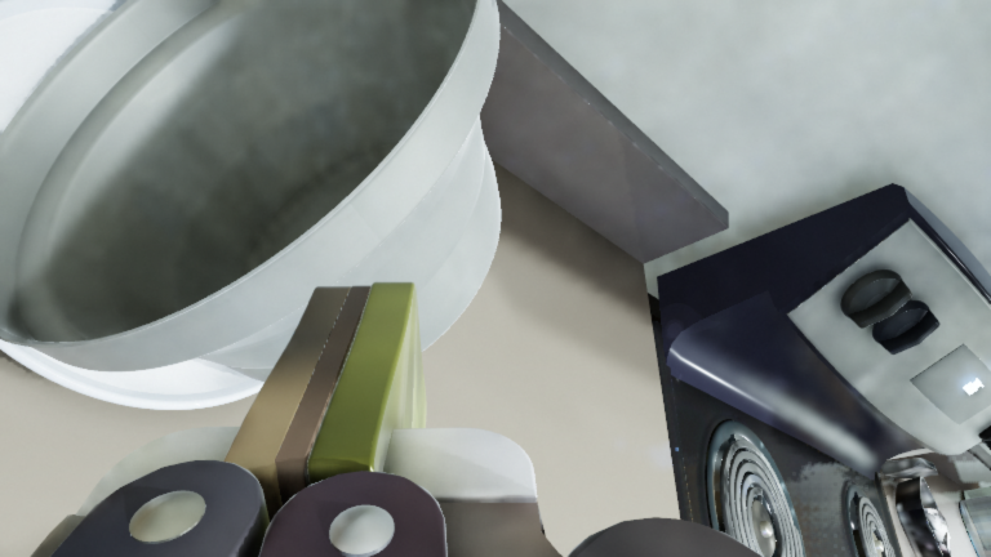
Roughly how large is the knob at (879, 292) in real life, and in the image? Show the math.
True size ≈ 5.8 cm
Edge pixels: (848, 318), (900, 276)
Size in the image = √((900 − 848)² + (318 − 276)²) = 67 px
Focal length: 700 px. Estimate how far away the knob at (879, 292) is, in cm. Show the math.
Depth = focal length × true size ÷ size in the image = 700 × 5.8 ÷ 67 = 60.6 cm
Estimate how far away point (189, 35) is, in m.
0.33
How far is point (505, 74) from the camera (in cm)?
51.8
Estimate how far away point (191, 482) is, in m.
0.05
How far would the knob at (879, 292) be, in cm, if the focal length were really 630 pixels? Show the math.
Depth = focal length × true size ÷ size in the image = 630 × 5.8 ÷ 67 = 54.5 cm
